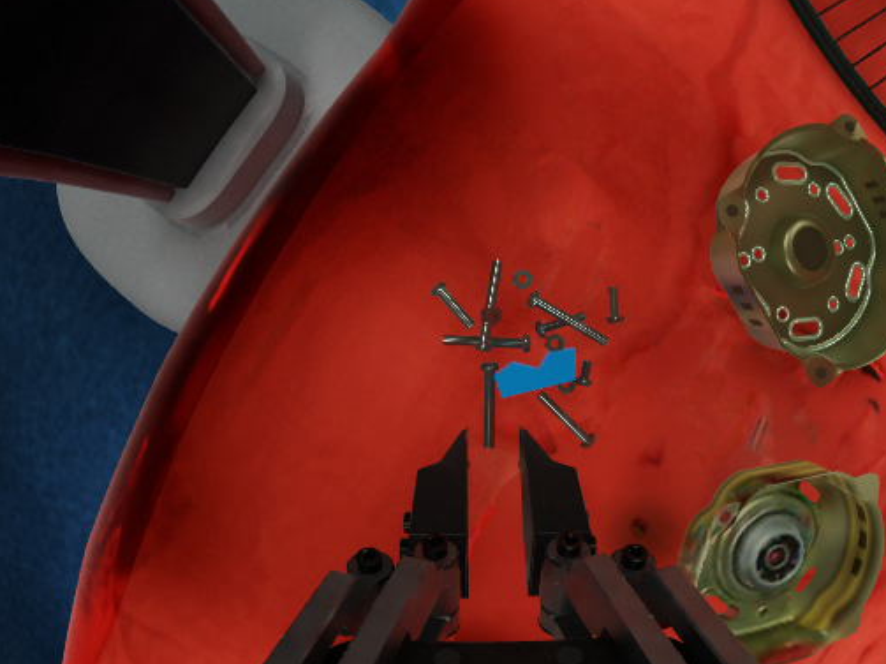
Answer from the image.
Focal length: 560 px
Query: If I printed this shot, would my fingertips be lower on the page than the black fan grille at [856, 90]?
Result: yes
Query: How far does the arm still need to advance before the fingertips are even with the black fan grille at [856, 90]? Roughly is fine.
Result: 0.05m
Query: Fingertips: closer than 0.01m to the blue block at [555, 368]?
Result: no
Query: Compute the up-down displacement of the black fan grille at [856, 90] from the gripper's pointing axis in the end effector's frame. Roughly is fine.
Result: 0.12m up
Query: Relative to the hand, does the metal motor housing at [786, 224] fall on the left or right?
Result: right
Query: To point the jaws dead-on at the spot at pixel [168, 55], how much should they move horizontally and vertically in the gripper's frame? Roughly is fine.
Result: 0.26m left, 0.18m up
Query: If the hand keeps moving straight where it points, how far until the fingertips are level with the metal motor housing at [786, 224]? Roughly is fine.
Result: 0.03m
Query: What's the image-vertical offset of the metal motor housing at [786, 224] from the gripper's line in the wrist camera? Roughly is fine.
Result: 0.06m up
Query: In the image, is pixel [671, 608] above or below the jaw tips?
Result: below
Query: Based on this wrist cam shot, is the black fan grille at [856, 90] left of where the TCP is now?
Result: no
